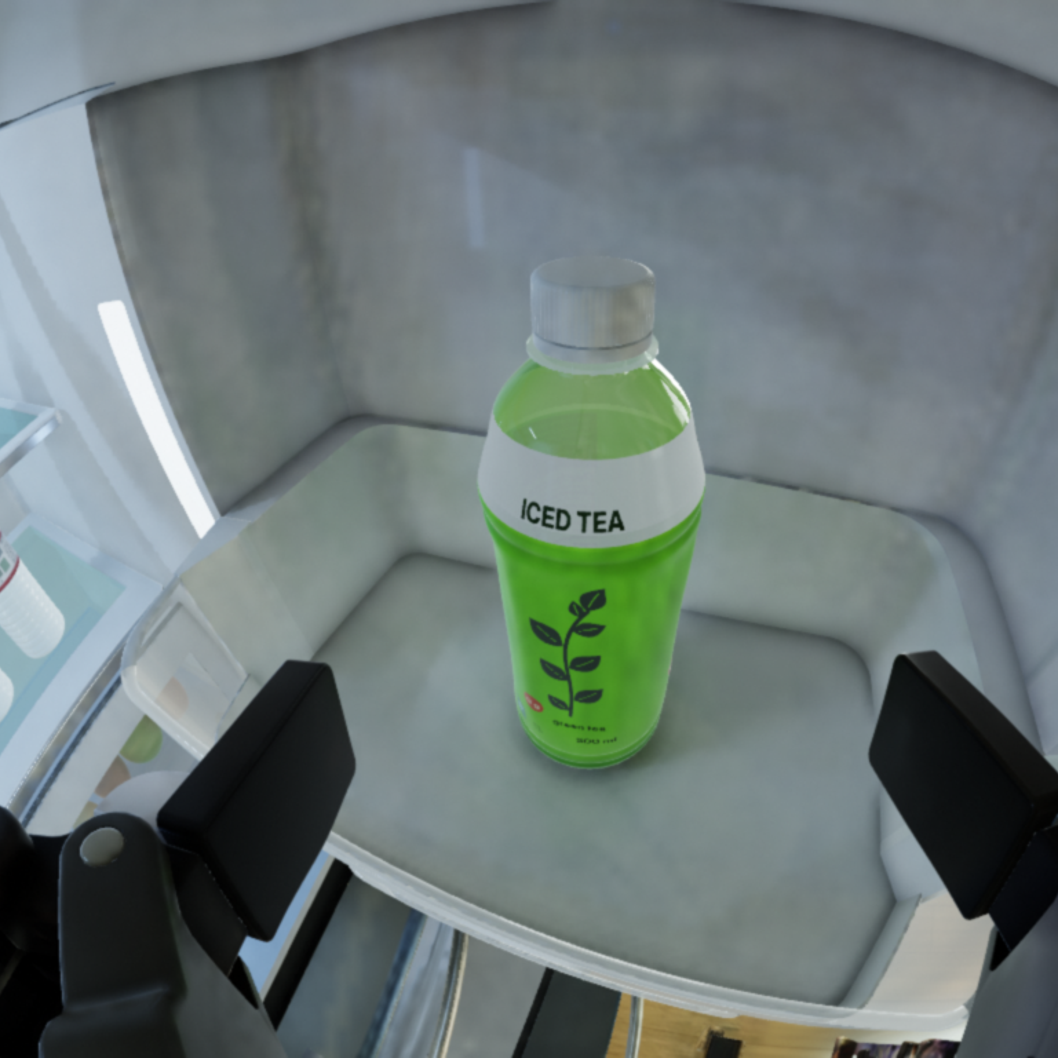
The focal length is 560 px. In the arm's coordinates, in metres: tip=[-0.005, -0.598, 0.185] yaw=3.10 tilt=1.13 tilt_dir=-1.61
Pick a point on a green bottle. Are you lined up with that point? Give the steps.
Green bottle: pixel (630, 459)
Where the gripper would land if it went straight down: (596, 877)
Error right in the picture ≈ 0.006 m
Error up in the picture ≈ 0.055 m
Picture right, in the arm's axes = (cos(yaw), sin(yaw)) = (cos(3.10), sin(3.10)) = (-0.999, 0.042)
Picture up, in the arm's axes = (-sin(yaw), cos(yaw)) = (-0.042, -0.999)
Move = error right · picture right + error up · picture up = 0.006 · (-0.999, 0.042) + 0.055 · (-0.042, -0.999) = (-0.008, -0.055) m
Target = tip + move = (-0.005, -0.598) + (-0.008, -0.055) = (-0.013, -0.653) m
Distance to move = √((-0.008)² + (-0.055)²) = 0.056 m
Lined up (within 0.02 m)? 0.056 ≥ 0.02, so no
